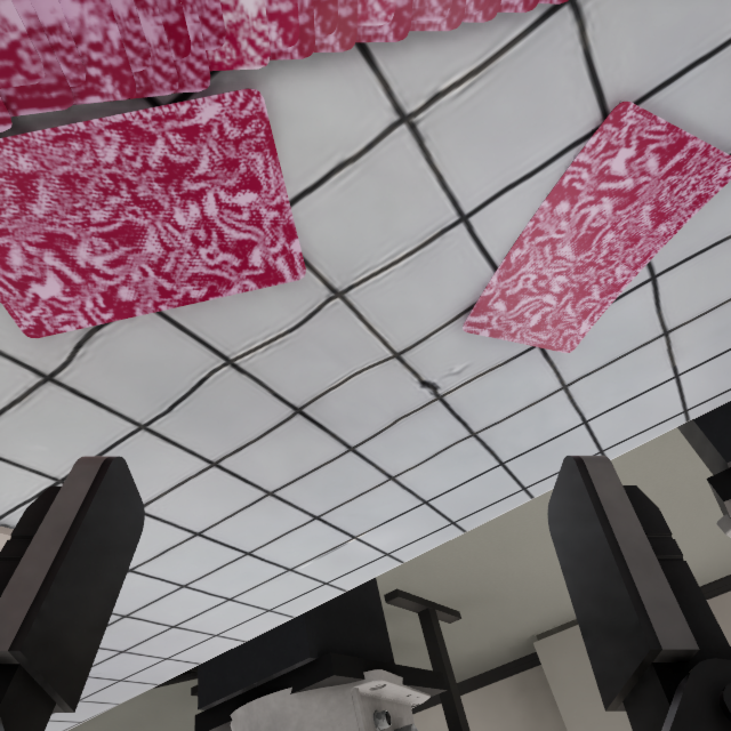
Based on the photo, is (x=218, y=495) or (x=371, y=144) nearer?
(x=371, y=144)

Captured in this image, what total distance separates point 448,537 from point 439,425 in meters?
0.123

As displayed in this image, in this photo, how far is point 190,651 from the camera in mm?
390

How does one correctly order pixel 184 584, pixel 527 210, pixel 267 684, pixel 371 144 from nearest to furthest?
pixel 371 144 → pixel 527 210 → pixel 184 584 → pixel 267 684

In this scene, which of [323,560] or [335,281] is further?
[323,560]

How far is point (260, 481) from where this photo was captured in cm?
25.1

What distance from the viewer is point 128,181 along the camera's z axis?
138 millimetres

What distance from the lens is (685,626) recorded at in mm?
75

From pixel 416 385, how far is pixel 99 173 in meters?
0.138

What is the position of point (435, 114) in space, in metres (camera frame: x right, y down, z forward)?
(0.019, -0.067, 0.144)

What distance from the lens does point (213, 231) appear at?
154 millimetres

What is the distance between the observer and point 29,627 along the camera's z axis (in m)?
0.075

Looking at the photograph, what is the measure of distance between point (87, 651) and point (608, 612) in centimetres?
8.6

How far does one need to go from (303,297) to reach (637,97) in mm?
115

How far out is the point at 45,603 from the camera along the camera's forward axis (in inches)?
3.07

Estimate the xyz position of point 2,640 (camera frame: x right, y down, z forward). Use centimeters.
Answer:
(-5.0, 3.8, 7.3)

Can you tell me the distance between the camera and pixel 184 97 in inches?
5.04
